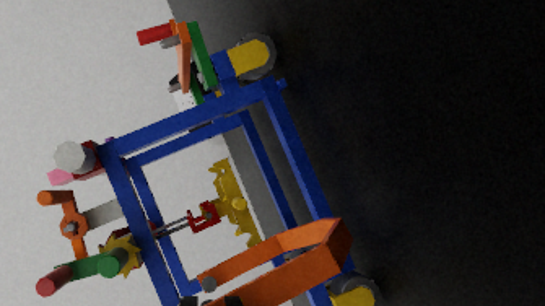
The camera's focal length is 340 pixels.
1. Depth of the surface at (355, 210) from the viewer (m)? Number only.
0.318
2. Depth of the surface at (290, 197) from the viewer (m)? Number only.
0.491
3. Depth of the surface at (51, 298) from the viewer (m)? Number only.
0.676
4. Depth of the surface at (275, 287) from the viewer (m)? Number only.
0.146
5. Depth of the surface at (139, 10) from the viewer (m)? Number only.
0.772
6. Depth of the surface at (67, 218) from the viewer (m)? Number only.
0.258
